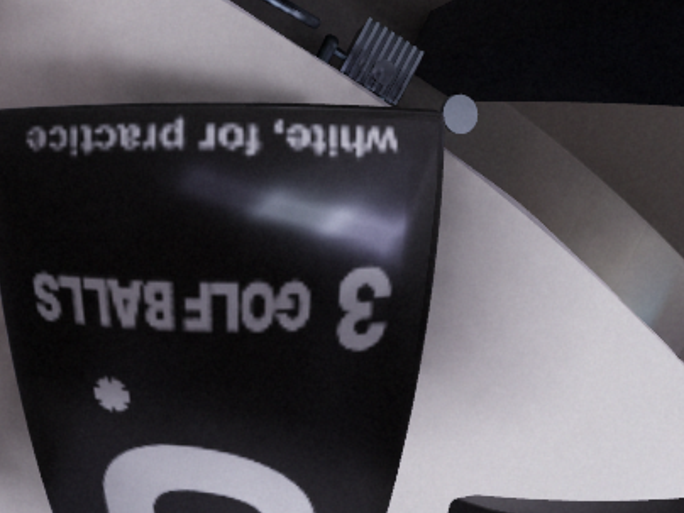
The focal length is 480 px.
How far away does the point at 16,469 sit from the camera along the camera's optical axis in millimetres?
85

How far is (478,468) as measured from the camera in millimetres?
109

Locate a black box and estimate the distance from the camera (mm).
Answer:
[204, 256], 38 mm

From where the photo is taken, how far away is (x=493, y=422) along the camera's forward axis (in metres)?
0.106

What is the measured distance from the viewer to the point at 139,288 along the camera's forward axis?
3.8 centimetres

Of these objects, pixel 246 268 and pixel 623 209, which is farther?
pixel 623 209

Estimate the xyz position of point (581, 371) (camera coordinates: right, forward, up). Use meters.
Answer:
(0.060, 0.109, -0.029)

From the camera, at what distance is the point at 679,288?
1.303 metres

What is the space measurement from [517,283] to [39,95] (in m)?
0.098

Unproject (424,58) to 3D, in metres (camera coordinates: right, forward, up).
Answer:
(0.160, 0.823, 0.352)

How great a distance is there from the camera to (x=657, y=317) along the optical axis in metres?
1.310

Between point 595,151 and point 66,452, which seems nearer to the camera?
point 66,452

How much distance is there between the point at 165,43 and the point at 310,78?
2.5 cm

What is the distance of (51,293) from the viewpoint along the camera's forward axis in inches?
1.44

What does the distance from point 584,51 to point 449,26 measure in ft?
1.230

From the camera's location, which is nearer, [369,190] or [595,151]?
[369,190]

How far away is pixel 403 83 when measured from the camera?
1.949 feet

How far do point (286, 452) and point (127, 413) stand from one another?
16 millimetres
